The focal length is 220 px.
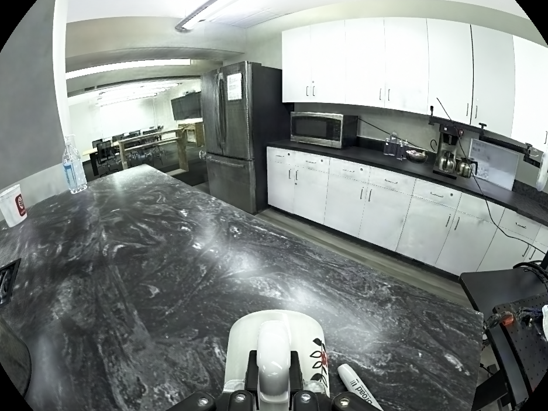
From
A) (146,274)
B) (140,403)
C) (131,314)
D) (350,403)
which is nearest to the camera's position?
(350,403)

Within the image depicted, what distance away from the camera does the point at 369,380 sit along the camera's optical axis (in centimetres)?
19.0

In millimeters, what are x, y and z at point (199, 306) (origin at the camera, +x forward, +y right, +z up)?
(310, -119, -161)

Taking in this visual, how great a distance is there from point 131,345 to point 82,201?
81.5cm

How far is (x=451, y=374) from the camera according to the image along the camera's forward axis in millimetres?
160

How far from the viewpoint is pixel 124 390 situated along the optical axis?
15.8cm

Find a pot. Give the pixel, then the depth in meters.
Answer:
[445,165], 1.361 meters

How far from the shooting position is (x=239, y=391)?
7.9 cm

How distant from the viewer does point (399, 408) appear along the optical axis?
145mm

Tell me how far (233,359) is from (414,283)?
1894mm

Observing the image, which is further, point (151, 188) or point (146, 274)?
point (151, 188)

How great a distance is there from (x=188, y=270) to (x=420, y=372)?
0.42 m

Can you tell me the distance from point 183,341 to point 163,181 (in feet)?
2.56

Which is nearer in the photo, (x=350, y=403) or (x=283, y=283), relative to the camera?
(x=350, y=403)

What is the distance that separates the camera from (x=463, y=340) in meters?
0.20

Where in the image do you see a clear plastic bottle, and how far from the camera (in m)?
(79,182), 0.795 m

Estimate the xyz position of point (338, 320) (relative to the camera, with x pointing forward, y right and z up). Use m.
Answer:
(0.285, 0.097, -0.171)

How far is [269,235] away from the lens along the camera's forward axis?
1.641 feet

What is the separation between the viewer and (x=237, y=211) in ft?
2.00
